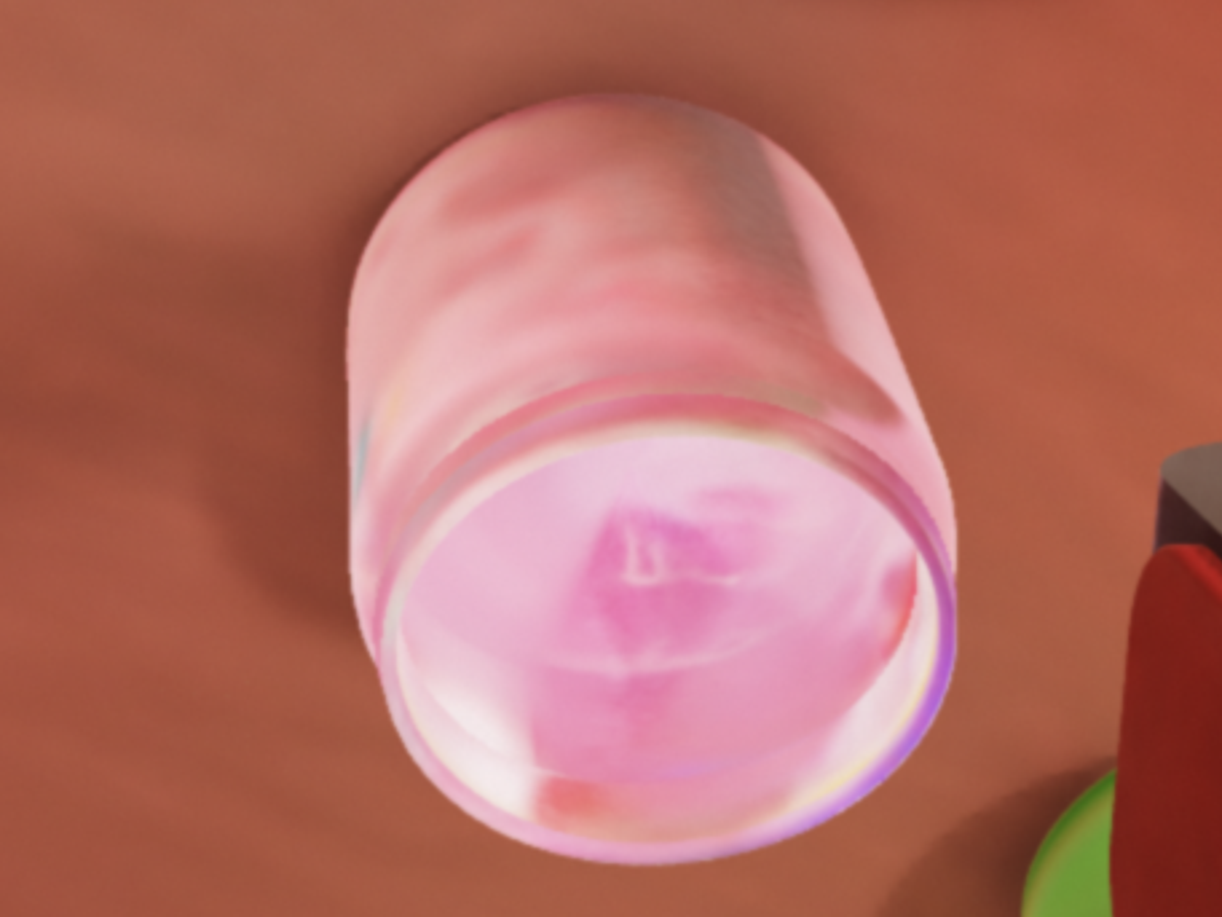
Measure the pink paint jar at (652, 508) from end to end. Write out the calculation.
Actual span ≈ 12.0 cm
Edge pixels: (645, 96), (659, 862)
Span in the image = √((659 - 645)² + (862 - 96)²) = 766 px
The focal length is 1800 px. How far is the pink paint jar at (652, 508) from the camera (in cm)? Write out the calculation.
Distance = focal length · actual span / span in the image = 1800 · 12.0 / 766 = 28.2 cm
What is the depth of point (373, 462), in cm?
25.7
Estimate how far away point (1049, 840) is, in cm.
38.7
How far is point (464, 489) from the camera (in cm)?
23.4
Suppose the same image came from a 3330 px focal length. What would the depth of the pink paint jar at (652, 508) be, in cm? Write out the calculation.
Distance = focal length · actual span / span in the image = 3330 · 12.0 / 766 = 52.2 cm
